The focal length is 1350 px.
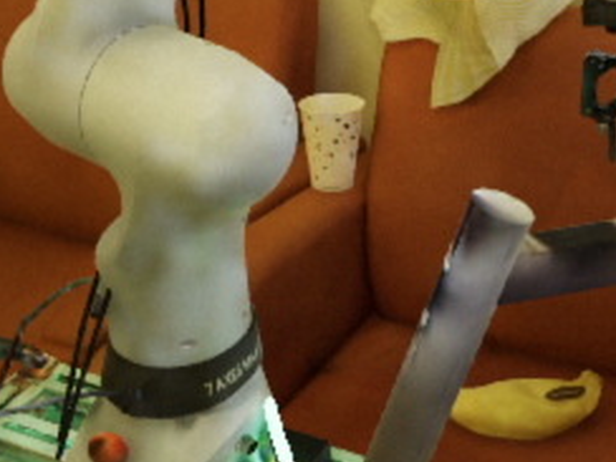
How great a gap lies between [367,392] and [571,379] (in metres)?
0.259

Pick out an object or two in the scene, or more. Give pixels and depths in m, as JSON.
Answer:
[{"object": "white paper cup", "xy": [337, 137], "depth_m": 1.757}, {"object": "yellow banana plush", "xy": [496, 405], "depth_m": 1.600}]

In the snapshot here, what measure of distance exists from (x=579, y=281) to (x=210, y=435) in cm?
41.7

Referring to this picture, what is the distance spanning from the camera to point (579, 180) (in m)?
1.640

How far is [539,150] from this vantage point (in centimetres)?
166.6

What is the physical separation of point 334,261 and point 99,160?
33.21 inches

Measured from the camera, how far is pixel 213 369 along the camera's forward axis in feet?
3.358

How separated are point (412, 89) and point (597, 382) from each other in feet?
1.483

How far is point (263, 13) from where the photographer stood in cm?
189.1

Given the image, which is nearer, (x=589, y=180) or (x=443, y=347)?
(x=443, y=347)

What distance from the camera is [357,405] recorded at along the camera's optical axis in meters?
1.684

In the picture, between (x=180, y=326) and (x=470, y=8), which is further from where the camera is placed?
(x=470, y=8)

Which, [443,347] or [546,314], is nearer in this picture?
[443,347]

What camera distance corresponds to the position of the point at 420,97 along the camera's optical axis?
1.753 meters

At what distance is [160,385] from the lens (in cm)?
101.9

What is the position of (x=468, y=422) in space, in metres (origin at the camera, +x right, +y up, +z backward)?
(0.192, -0.229, -1.609)

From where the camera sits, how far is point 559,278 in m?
0.694

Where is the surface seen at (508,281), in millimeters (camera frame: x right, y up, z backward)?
(103, -26, -689)
